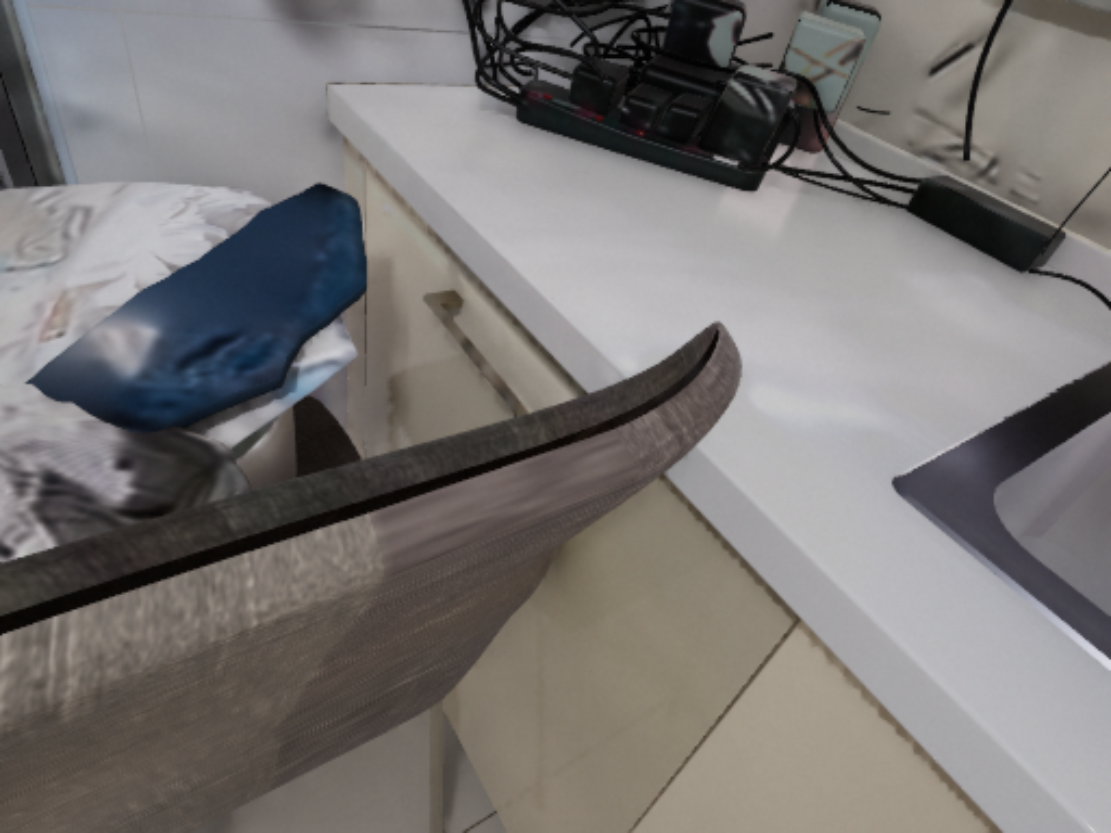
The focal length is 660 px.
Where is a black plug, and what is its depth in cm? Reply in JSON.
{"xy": [649, 113], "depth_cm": 67.3}
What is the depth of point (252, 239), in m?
0.497
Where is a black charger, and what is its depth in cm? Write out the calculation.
Location: (1014, 226)
Endpoints: (973, 247), (997, 199)
Apparent span = sqrt((997 - 973)^2 + (247 - 199)^2) = 54 px
Real span ≈ 5.6 cm
Distance = focal length * real span / apparent span = 660 * 5.6 / 54 = 68.4 cm
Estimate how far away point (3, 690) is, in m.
0.143
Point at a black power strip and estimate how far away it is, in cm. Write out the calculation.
Location: (554, 107)
Endpoints: (521, 97), (763, 178)
Apparent span = sqrt((763 - 521)^2 + (178 - 97)^2) = 255 px
Real span ≈ 26.3 cm
Distance = focal length * real span / apparent span = 660 * 26.3 / 255 = 68.1 cm
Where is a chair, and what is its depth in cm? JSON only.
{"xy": [359, 580], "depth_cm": 18.7}
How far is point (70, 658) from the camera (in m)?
0.149
